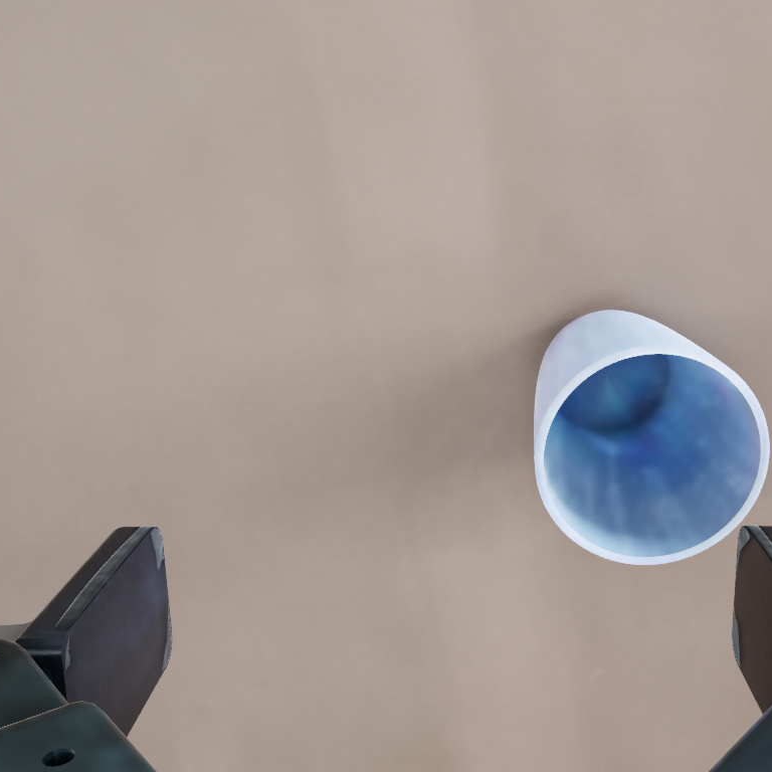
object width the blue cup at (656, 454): 0.085 m
